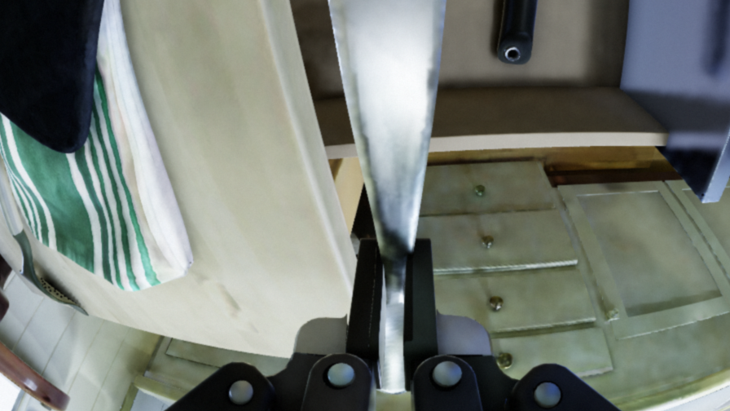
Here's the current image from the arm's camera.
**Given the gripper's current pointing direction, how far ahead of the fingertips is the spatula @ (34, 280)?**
0.056 m

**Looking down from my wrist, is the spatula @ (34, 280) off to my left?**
Yes

